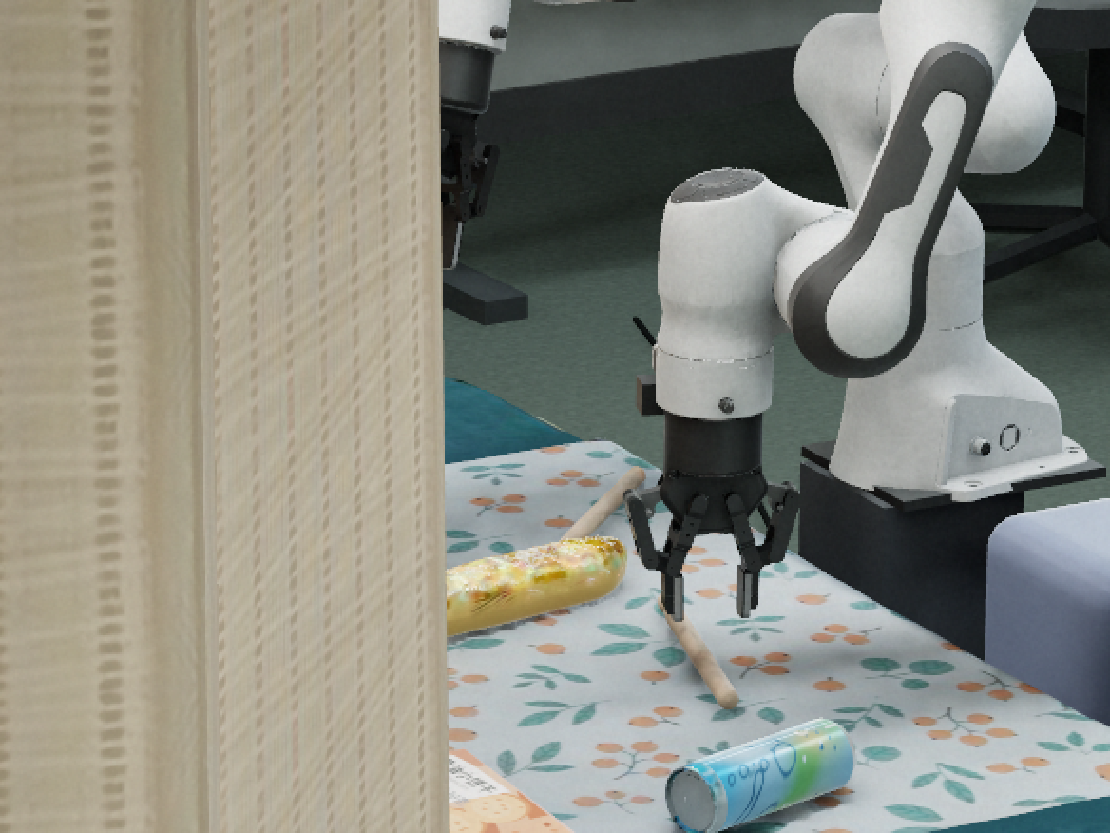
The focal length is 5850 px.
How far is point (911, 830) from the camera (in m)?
4.226
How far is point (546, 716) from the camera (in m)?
4.437
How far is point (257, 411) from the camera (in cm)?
326.0
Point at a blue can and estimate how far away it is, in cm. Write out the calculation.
Position in the image: (744, 792)
Edges: (667, 809), (853, 745)
Apparent size = √((853 - 667)² + (809 - 745)²) = 197 px
Actual size ≈ 15.1 cm
Distance from the camera = focal length · actual size / apparent size = 5850 · 15.1 / 197 = 448.4 cm
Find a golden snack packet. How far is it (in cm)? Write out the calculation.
Position in the image: (491, 582)
Edges: (526, 549), (542, 614)
Apparent size = √((542 - 526)² + (614 - 549)²) = 67 px
Actual size ≈ 5.5 cm
Distance from the camera = focal length · actual size / apparent size = 5850 · 5.5 / 67 = 480.2 cm
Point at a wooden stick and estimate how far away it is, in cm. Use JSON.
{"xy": [683, 630], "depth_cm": 457.9}
